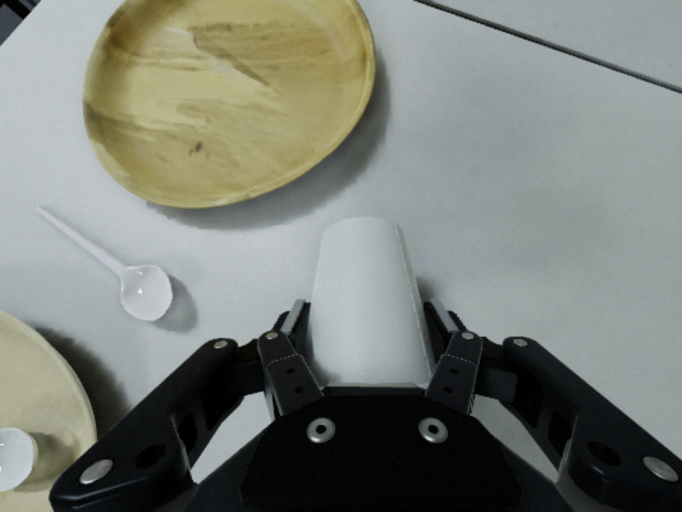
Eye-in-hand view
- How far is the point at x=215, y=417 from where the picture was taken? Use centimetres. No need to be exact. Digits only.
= 10
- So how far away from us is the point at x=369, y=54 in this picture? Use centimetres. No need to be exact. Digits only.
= 22
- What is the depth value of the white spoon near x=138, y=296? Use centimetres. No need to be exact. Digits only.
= 22
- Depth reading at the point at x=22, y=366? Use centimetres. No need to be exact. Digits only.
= 22
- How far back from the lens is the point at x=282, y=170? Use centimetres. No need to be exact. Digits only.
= 23
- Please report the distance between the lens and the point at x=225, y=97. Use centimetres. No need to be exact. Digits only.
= 25
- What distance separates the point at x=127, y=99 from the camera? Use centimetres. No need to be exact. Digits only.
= 26
